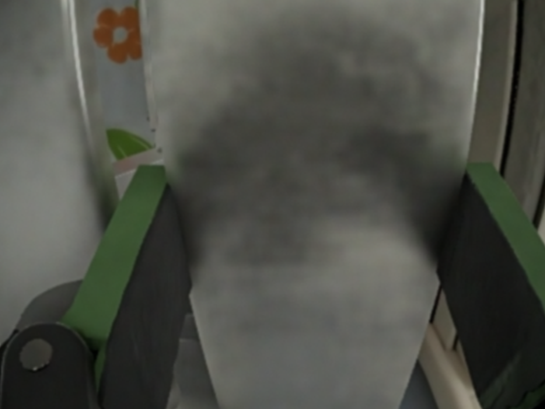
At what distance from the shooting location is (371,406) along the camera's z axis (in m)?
0.105

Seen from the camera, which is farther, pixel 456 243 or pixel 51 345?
pixel 456 243

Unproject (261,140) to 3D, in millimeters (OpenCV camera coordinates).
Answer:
(-2, -10, 61)

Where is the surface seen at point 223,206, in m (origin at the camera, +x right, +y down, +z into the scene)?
(-0.009, 0.000, 0.068)

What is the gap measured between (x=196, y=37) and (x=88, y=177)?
0.106ft

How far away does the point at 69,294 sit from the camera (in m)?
0.053

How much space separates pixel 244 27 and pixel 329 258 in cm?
4.5

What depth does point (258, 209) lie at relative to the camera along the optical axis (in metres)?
0.068

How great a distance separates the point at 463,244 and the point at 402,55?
3.6cm

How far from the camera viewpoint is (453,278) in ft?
0.224

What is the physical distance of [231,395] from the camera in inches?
3.90

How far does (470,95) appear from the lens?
5.7cm

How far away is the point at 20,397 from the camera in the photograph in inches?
1.31

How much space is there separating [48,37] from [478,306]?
0.276 feet

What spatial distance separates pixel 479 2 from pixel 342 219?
4.5 centimetres

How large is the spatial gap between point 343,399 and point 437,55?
0.093m

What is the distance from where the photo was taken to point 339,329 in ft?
0.278

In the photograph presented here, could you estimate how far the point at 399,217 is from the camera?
0.227 feet

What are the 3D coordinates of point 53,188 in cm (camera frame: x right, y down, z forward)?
(-4.2, -0.2, 6.6)
